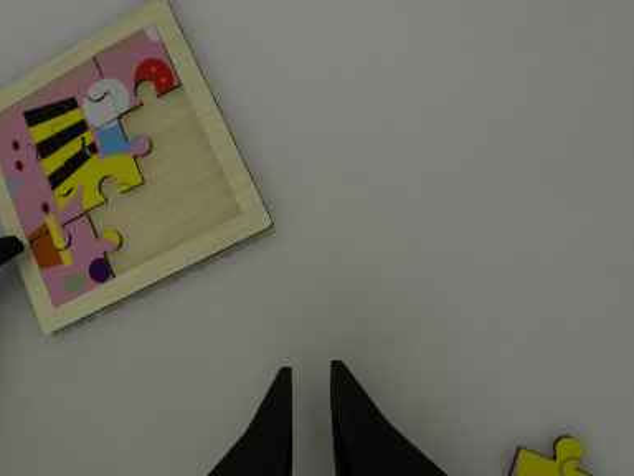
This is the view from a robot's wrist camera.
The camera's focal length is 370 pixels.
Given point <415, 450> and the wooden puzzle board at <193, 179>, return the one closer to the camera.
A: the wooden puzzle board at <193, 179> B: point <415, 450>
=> B: point <415, 450>
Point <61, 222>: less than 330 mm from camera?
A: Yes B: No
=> A: Yes
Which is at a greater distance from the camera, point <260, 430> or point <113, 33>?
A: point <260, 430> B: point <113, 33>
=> B: point <113, 33>
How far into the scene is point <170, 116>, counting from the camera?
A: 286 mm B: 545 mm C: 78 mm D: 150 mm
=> D: 150 mm
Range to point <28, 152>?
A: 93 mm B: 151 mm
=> B: 151 mm
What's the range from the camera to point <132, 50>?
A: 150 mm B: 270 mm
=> A: 150 mm
